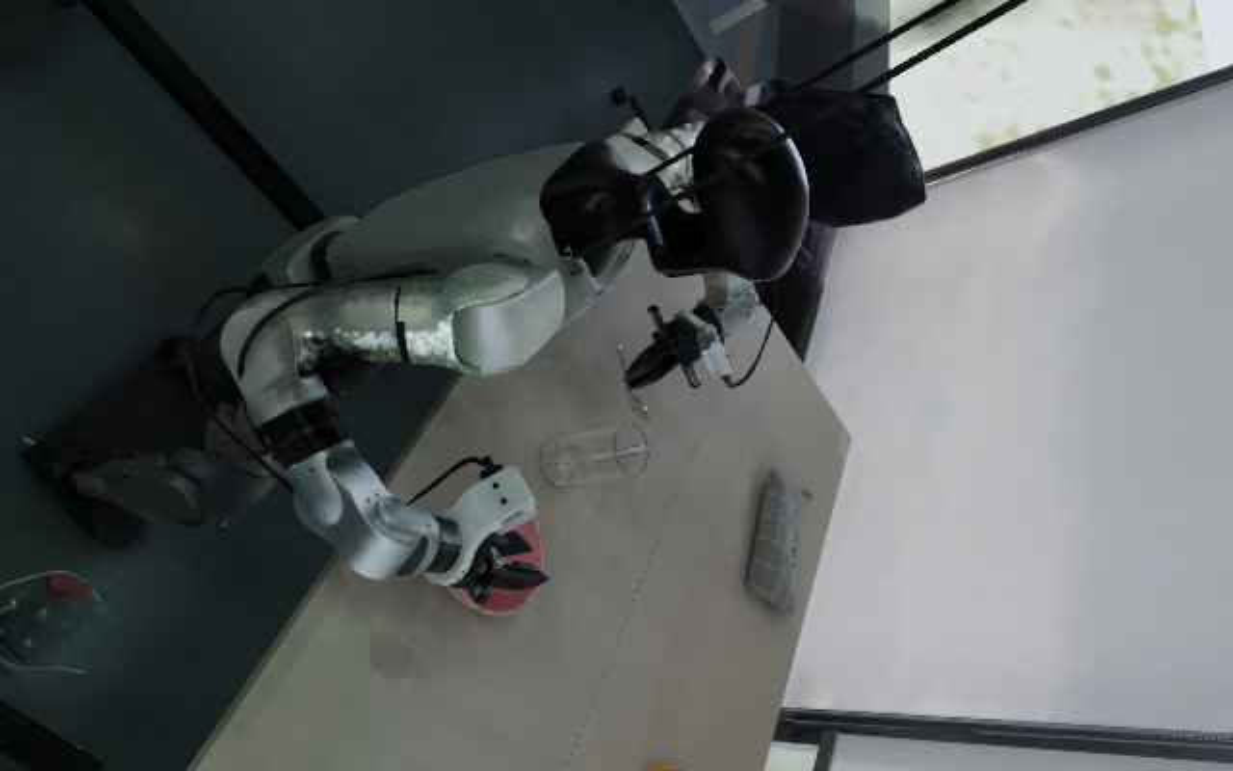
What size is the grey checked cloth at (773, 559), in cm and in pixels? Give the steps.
Physical span ≈ 20.2 cm
Opposite edges: (767, 601), (786, 485)
Span in pixels = √((786 − 767)² + (601 − 485)²) = 118 px
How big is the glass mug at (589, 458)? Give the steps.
Physical span ≈ 13.5 cm
Opposite edges: (545, 468), (647, 445)
Span in pixels = √((647 − 545)² + (468 − 445)²) = 105 px
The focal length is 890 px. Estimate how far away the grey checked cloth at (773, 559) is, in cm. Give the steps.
Distance from the camera = focal length × physical span ÷ span in pixels = 890 × 20.2 ÷ 118 = 152.4 cm
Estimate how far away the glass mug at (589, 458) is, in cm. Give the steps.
Distance from the camera = focal length × physical span ÷ span in pixels = 890 × 13.5 ÷ 105 = 114.4 cm
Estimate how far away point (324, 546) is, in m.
1.741
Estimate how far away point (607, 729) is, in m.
1.147
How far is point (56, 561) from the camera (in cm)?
139.7
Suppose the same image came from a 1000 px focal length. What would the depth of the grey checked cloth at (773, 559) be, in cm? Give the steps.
Distance from the camera = focal length × physical span ÷ span in pixels = 1000 × 20.2 ÷ 118 = 171.2 cm
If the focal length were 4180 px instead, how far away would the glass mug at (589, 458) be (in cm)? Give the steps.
Distance from the camera = focal length × physical span ÷ span in pixels = 4180 × 13.5 ÷ 105 = 537.4 cm
